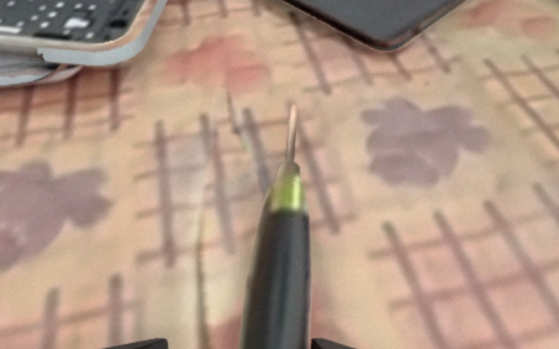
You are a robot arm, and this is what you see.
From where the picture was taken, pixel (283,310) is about 3.3 inches away.
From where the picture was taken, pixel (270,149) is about 5.1 inches away.
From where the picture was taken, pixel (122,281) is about 4.0 inches away.
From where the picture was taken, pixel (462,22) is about 6.7 inches away.
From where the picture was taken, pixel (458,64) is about 6.0 inches away.
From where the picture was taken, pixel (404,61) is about 6.1 inches away.
